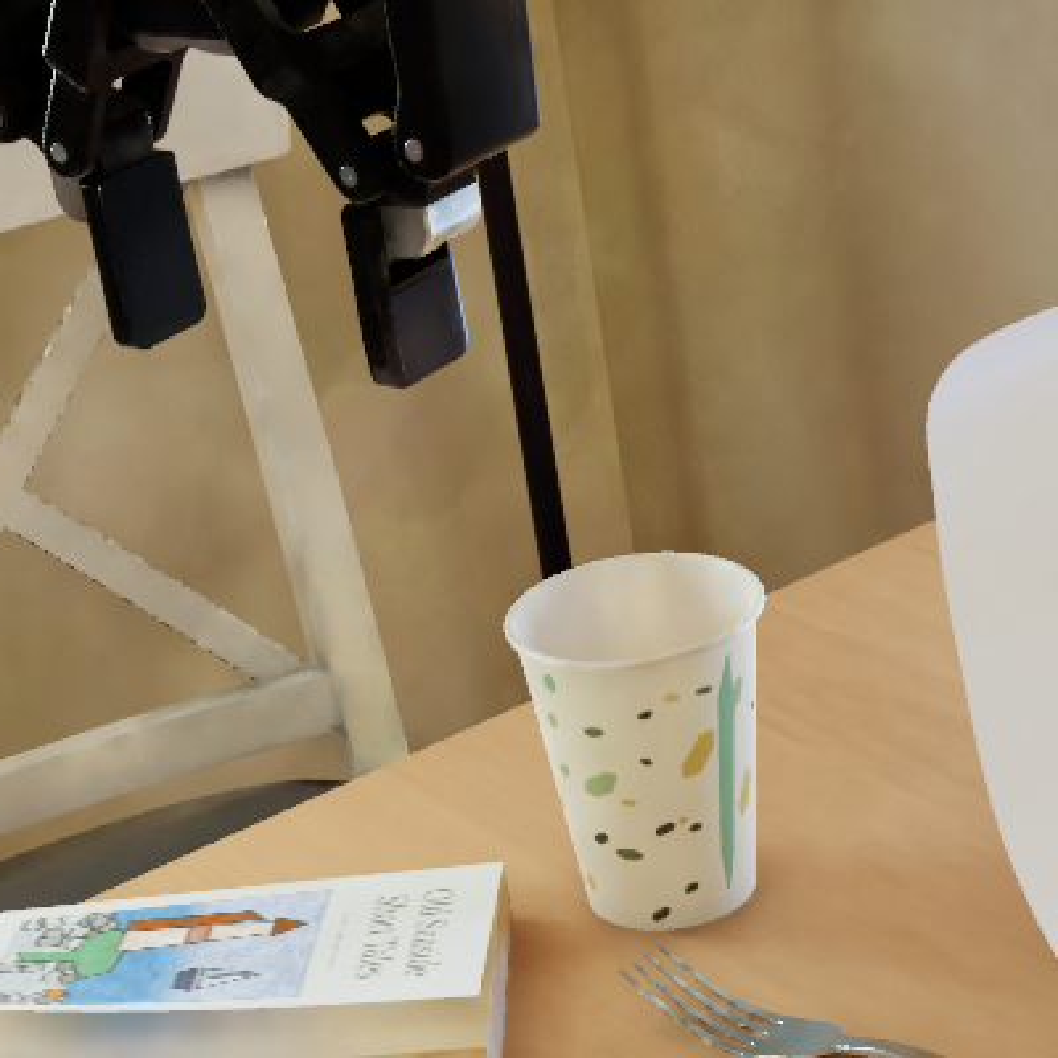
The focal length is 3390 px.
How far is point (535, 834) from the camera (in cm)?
125.8
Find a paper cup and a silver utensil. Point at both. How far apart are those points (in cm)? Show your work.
Paper cup: pixel (636, 789), depth ≈ 114.8 cm
Silver utensil: pixel (773, 1040), depth ≈ 109.4 cm
Gap in the image plane ≈ 8.6 cm
Depth gap = 114.8 − 109.4 = 5.4 cm
Straight-line distance = √(gap in the image plane² + depth gap²) = √(8.6² + 5.4²) = 10.2 cm
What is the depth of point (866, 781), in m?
1.249
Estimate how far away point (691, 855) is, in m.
1.161
